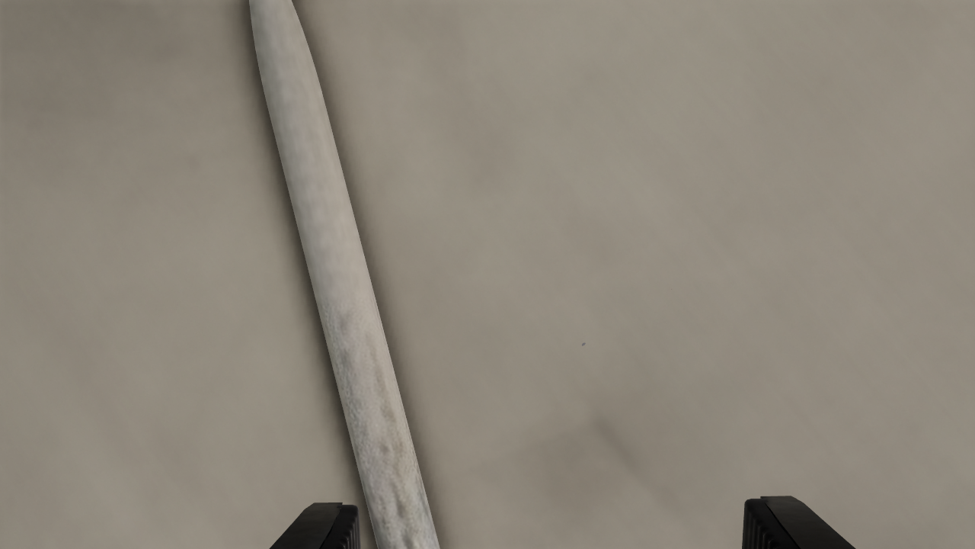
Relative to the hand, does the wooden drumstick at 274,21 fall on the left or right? left
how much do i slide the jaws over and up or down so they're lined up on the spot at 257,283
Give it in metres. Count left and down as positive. 0.072, 0.000
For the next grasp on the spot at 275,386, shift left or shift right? left
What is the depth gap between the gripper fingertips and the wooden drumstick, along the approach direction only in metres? 0.131
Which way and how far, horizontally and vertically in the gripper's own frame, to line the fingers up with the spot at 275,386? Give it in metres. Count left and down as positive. 0.066, 0.024
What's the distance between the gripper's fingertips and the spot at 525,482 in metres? 0.105
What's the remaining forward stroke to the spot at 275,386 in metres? 0.105
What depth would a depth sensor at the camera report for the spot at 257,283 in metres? 0.233
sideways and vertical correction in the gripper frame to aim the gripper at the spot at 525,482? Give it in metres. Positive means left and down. 0.002, 0.044
